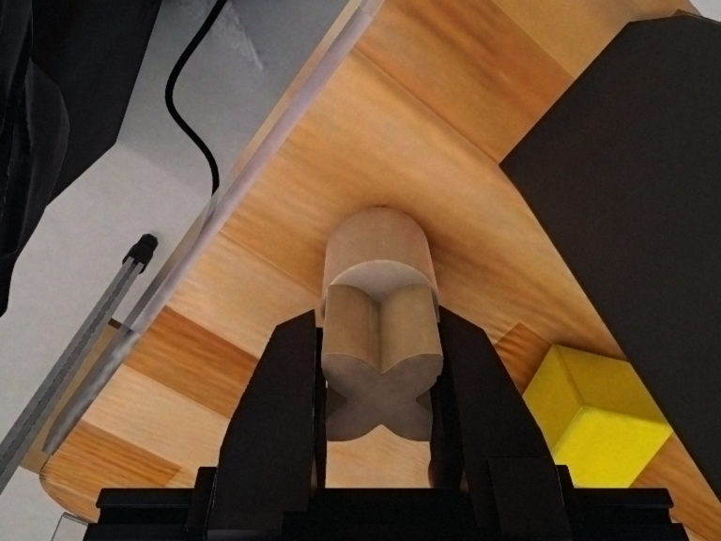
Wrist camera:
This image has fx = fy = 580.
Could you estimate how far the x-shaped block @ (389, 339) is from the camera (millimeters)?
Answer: In this image, the depth of the x-shaped block @ (389, 339) is roughly 122mm.
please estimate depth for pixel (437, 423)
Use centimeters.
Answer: Measured from the camera, pixel (437, 423) is 11.3cm away.
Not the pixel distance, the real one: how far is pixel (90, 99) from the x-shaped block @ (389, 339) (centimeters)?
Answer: The vector from pixel (90, 99) to the x-shaped block @ (389, 339) has a length of 51.2cm.
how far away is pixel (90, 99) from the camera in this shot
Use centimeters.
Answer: The depth of pixel (90, 99) is 53.3cm.
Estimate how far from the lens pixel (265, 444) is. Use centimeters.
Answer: Relative to the camera, pixel (265, 444) sits at a depth of 9.9cm.
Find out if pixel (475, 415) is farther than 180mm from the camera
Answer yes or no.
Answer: no
